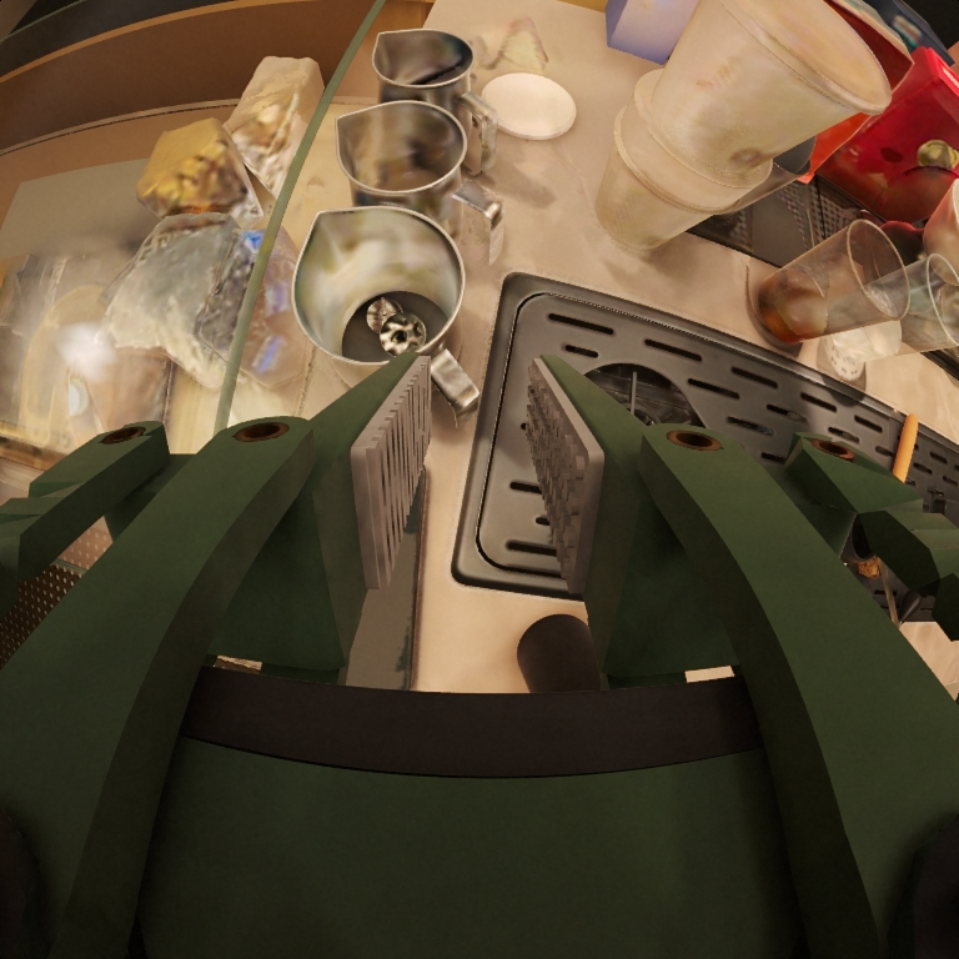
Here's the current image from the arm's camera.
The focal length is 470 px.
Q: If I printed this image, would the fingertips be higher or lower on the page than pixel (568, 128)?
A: lower
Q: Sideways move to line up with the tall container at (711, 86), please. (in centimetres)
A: 9.2 centimeters right
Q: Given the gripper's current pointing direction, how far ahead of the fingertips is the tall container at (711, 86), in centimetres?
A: ~6.2 centimeters
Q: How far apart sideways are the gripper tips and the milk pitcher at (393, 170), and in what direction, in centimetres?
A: 5.2 centimeters left
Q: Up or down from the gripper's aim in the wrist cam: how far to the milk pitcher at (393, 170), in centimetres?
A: 10.1 centimeters up
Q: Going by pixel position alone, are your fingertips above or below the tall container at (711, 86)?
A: below
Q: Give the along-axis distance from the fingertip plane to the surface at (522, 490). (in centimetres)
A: ~13.8 centimeters
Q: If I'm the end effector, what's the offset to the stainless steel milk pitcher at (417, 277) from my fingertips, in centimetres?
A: 3.6 centimeters left, then 3.2 centimeters up, then 15.9 centimeters forward
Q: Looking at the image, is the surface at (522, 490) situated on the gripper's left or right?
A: right
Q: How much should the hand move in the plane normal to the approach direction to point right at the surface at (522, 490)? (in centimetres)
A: 2.6 centimeters right, then 9.3 centimeters down
